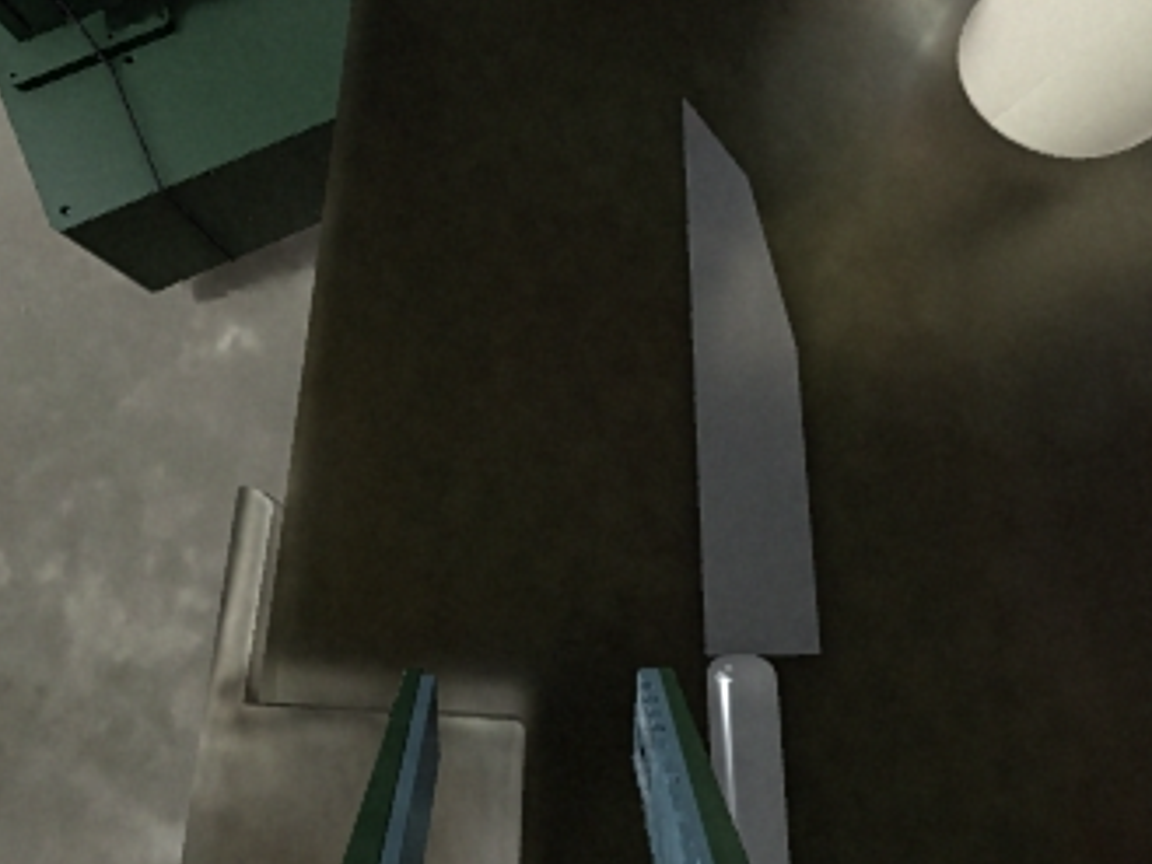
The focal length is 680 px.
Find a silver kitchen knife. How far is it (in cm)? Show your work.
Location: (747, 606)
Edges: (700, 542), (811, 537)
Apparent span = √((811 − 700)² + (542 − 537)²) = 111 px
Real span ≈ 3.4 cm
Distance from the camera = focal length × real span / apparent span = 680 × 3.4 / 111 = 20.8 cm
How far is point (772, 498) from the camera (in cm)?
21.1
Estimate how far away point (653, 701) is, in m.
0.138
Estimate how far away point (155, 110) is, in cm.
75.4
